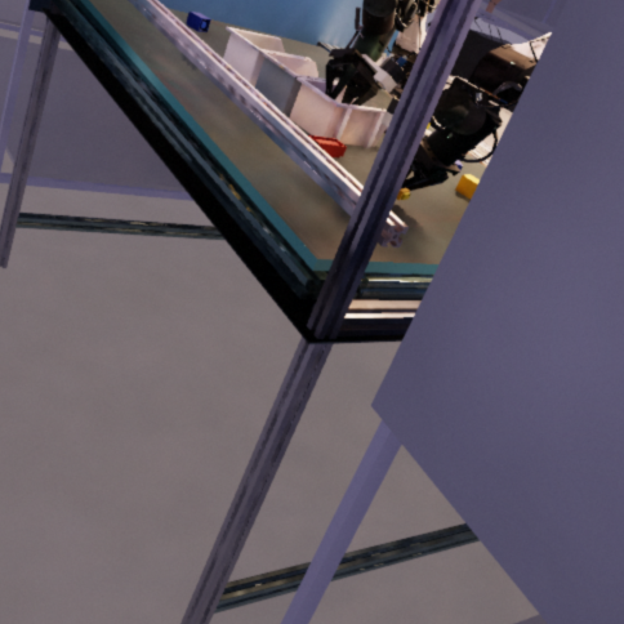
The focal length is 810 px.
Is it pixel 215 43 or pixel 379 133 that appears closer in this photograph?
pixel 379 133

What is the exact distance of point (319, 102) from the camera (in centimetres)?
143.9

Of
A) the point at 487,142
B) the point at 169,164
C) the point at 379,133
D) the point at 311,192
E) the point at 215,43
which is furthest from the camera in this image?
the point at 487,142

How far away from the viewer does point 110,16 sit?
165.6 cm

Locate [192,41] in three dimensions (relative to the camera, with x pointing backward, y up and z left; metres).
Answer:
(-1.348, 0.454, 0.200)

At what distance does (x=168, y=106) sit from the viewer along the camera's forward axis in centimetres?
136.5

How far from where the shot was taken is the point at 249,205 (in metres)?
1.15

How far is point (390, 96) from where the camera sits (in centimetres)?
200.2

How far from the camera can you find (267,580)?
1.38 metres

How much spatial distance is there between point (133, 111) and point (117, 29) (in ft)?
0.79

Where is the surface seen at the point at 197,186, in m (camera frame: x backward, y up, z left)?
(-1.287, 0.200, 0.181)

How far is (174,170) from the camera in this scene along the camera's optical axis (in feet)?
4.28

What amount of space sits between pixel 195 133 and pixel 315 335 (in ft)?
1.52

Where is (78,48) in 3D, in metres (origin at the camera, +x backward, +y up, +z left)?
(-1.664, 0.543, 0.480)

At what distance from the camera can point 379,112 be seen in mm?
1475

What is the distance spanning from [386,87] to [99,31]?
607 millimetres

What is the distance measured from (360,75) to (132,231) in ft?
3.35

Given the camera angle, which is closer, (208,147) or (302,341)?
(302,341)

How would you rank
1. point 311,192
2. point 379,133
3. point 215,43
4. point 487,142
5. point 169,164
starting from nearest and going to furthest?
point 311,192 < point 169,164 < point 379,133 < point 215,43 < point 487,142

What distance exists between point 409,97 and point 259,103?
1.153ft

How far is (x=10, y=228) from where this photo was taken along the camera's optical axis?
82.35 inches

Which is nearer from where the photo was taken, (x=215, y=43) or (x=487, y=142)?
(x=215, y=43)

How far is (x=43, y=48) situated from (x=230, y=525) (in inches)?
48.33
